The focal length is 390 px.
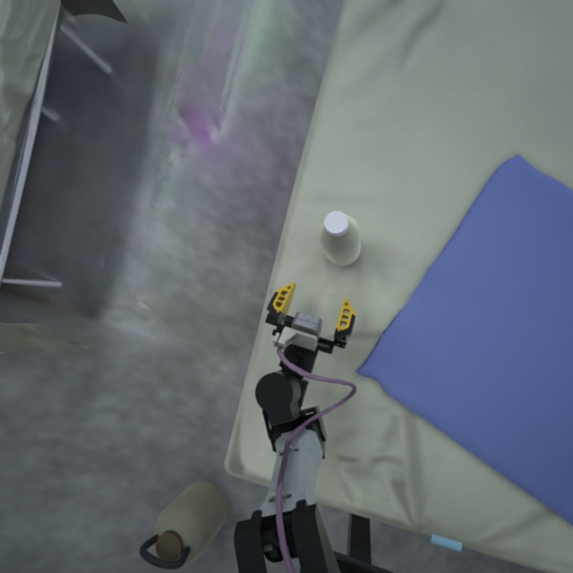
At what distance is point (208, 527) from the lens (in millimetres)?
1071

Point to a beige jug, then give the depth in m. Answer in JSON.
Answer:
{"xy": [201, 523], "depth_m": 1.061}

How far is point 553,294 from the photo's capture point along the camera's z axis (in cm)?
67.5

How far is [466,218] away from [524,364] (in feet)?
0.909

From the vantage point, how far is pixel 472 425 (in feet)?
2.221

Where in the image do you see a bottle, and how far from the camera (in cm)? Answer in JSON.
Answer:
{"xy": [342, 238], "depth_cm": 59.8}

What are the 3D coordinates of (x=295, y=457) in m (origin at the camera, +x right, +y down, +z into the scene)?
(0.011, 0.228, 0.516)

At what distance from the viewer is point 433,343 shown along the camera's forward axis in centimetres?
70.4

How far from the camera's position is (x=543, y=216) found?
2.270 ft

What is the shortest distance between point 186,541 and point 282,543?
0.797 metres

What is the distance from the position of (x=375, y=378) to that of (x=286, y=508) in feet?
1.145

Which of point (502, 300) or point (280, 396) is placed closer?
point (280, 396)

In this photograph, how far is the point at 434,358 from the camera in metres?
0.701

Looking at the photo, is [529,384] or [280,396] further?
[529,384]

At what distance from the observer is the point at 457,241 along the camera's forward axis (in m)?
0.715

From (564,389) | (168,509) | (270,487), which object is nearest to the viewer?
(270,487)

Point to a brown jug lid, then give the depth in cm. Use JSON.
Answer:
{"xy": [174, 543], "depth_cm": 100.3}

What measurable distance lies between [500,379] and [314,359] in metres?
0.332

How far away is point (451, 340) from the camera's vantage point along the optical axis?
69.8 centimetres

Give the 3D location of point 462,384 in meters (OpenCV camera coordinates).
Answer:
(0.313, 0.174, 0.687)
